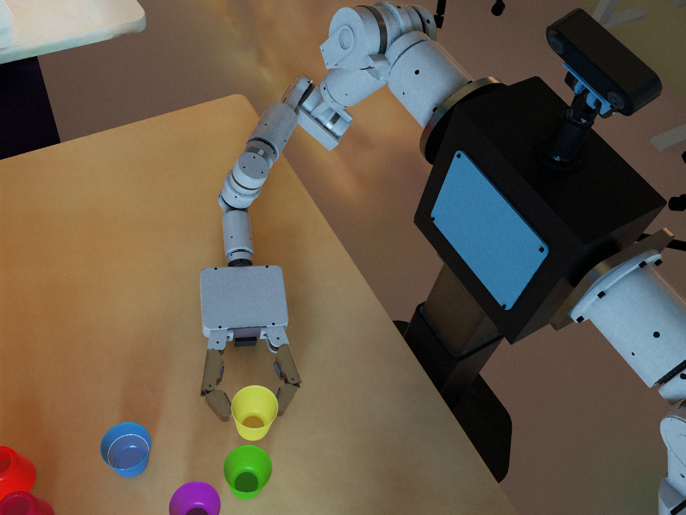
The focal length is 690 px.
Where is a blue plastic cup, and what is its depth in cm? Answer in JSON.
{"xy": [125, 459], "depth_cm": 113.0}
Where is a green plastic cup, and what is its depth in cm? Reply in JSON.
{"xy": [252, 478], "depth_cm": 118.2}
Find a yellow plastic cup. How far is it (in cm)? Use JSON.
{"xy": [246, 409], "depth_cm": 121.8}
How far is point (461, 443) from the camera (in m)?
1.27
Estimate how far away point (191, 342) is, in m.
1.31
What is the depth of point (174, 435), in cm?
120.6
